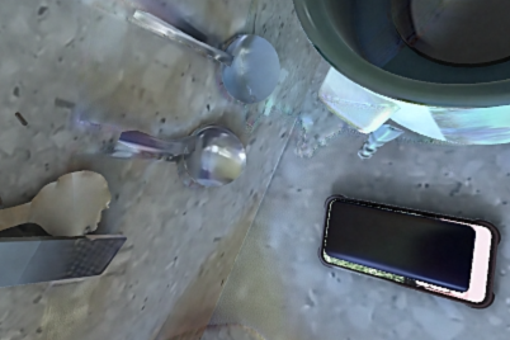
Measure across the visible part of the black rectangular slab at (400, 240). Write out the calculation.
True size ~ 6.5 cm
Edges: (394, 275), (406, 213)
Size in pixels = sqrt((406 - 394)**2 + (275 - 213)**2) = 63 px
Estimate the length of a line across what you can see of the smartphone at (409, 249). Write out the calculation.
True size ~ 8.1 cm
Edges: (403, 286), (416, 209)
Size in pixels = sqrt((416 - 403)**2 + (286 - 209)**2) = 78 px
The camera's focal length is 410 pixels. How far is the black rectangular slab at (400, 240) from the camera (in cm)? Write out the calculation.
Distance from the camera = focal length * true size / size in pixels = 410 * 6.5 / 63 = 42.3 cm
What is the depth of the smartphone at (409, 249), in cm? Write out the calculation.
Distance from the camera = focal length * true size / size in pixels = 410 * 8.1 / 78 = 42.6 cm
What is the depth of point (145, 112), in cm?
32.4
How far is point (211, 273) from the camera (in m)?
0.51
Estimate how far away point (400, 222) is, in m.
0.42
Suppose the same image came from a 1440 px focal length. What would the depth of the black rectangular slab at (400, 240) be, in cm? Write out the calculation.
Distance from the camera = focal length * true size / size in pixels = 1440 * 6.5 / 63 = 148.6 cm
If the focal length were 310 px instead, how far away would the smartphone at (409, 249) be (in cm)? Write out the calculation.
Distance from the camera = focal length * true size / size in pixels = 310 * 8.1 / 78 = 32.2 cm
